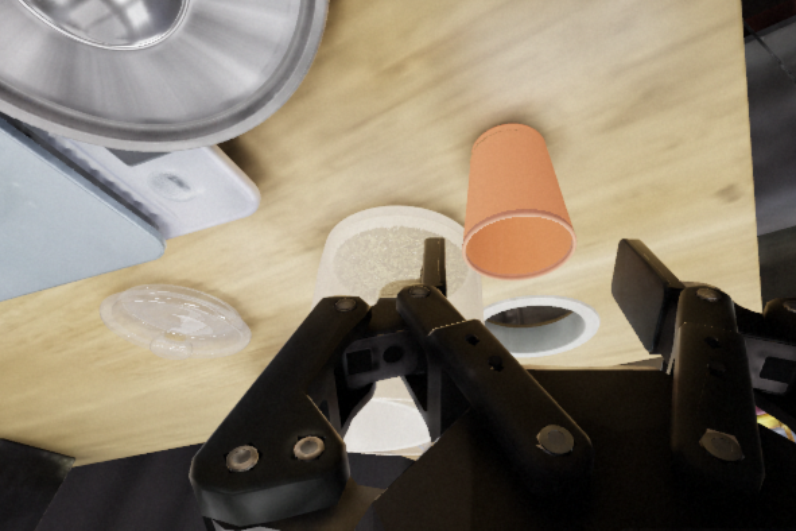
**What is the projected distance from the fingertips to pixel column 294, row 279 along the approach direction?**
That'd be 9.5cm.

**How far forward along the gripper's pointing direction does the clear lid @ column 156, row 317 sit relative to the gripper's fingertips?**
About 9.0cm along the axis.

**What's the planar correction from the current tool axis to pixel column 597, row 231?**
Go 5.0cm to the right and 2.0cm down.

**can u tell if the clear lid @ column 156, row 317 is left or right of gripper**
I'd say left.

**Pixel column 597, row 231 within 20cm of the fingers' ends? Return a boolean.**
True

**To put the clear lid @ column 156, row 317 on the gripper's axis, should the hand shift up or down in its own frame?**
Shift down.

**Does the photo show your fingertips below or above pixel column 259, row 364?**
The fingertips appear above pixel column 259, row 364 in the photo.

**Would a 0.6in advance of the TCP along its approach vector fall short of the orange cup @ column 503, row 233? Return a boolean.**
True

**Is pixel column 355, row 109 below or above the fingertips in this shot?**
Pixel column 355, row 109 appears above the fingertips in the shot.

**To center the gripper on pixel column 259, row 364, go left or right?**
From what I can see, left.

